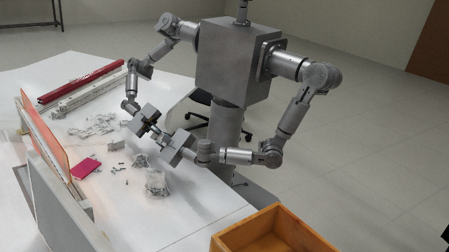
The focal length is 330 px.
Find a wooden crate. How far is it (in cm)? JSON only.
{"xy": [273, 243], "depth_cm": 114.4}
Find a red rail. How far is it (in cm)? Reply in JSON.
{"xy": [113, 66], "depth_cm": 239.6}
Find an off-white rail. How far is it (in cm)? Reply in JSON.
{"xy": [64, 103], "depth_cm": 180.0}
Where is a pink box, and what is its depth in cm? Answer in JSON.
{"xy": [90, 164], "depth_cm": 145.5}
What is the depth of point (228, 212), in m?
1.28
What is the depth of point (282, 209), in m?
1.12
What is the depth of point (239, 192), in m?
1.85
